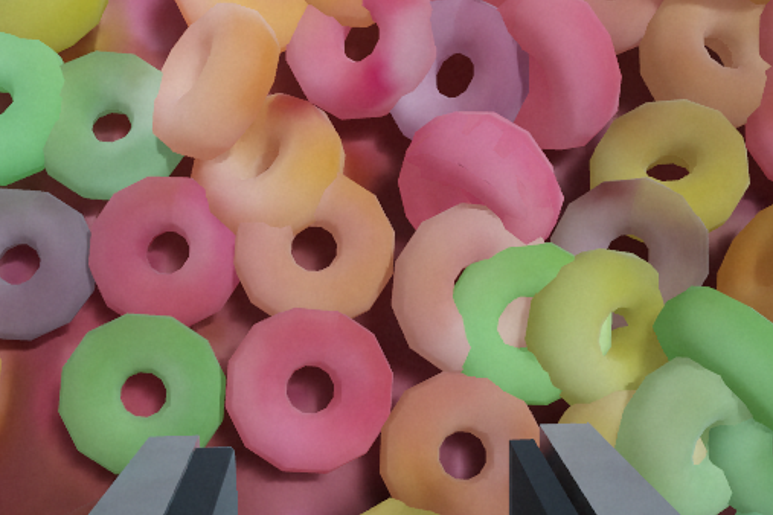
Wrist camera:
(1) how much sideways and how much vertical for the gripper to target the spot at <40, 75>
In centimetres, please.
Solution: 3.6 cm to the left, then 3.6 cm up
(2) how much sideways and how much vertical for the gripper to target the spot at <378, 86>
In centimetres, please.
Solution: 0.2 cm to the right, then 3.5 cm up
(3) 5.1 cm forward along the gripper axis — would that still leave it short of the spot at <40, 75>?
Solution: No
